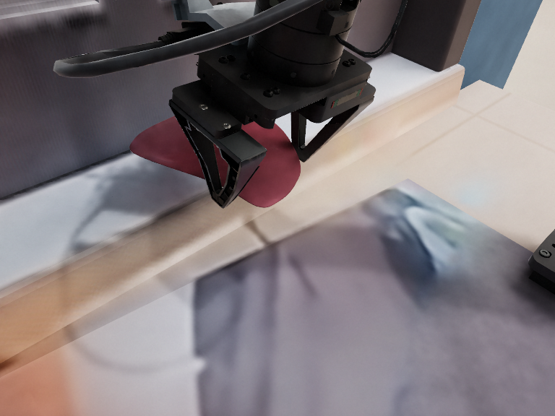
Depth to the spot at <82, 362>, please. About 32.7 centimetres.
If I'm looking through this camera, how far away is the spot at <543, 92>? It's 100.0 centimetres away.
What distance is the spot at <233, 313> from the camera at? Looks like 36.8 centimetres.
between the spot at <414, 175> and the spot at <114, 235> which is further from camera The spot at <414, 175>, I'd say.
